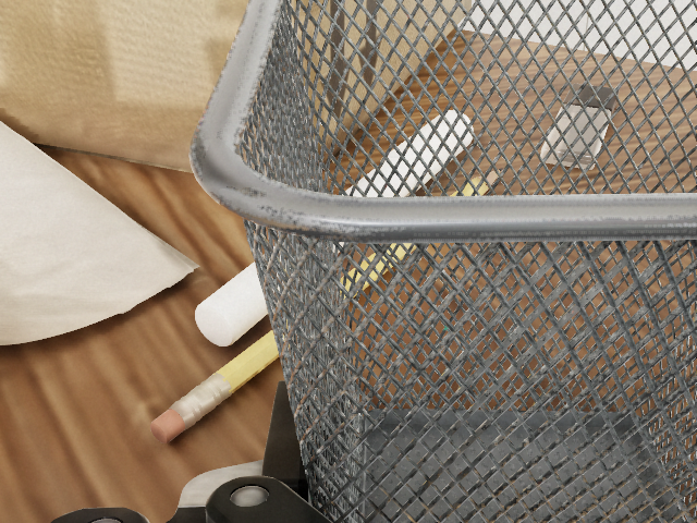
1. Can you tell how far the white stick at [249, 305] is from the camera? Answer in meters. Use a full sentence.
The depth of the white stick at [249, 305] is 0.233m.
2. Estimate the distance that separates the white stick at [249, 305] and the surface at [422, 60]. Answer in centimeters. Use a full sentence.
As the crow flies, the white stick at [249, 305] to the surface at [422, 60] is 9.7cm.
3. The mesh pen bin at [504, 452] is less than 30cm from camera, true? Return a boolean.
true
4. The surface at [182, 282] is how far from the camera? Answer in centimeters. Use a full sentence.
The z-distance from the camera to the surface at [182, 282] is 26.3cm.
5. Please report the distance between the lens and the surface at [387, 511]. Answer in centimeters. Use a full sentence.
From the viewpoint of this photo, the surface at [387, 511] is 17.9cm away.
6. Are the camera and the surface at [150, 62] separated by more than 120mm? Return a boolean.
true
